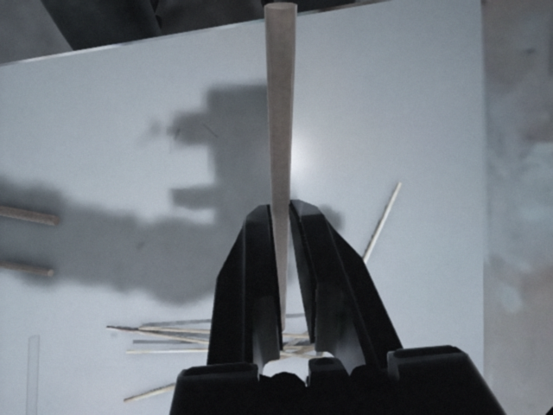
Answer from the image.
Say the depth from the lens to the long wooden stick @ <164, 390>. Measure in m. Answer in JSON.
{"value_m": 0.225}
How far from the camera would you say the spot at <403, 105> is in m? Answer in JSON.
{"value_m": 0.196}
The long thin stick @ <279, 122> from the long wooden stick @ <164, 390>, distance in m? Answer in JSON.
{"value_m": 0.250}
